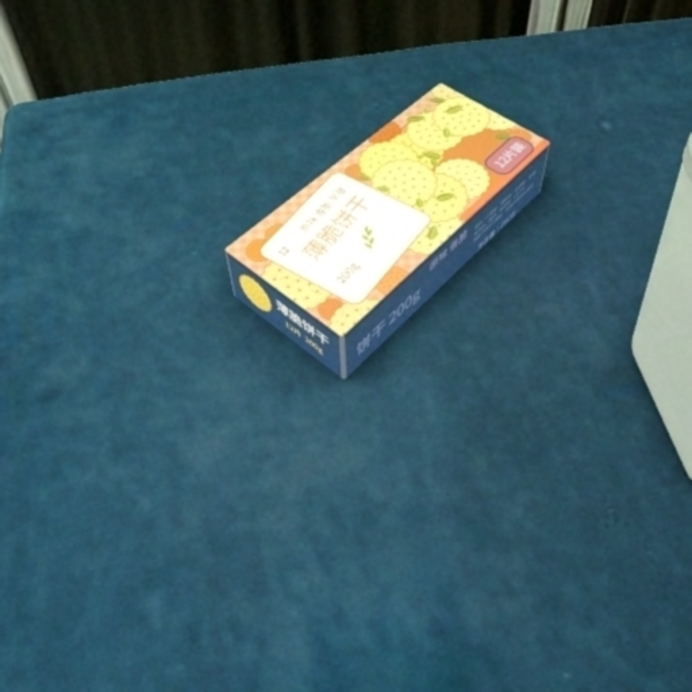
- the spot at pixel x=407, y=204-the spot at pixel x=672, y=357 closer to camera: The spot at pixel x=672, y=357.
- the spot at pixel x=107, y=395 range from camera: 57 centimetres.
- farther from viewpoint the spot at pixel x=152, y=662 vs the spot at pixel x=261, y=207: The spot at pixel x=261, y=207.
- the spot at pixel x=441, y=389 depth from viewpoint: 57 centimetres.
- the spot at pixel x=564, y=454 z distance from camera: 54 centimetres.
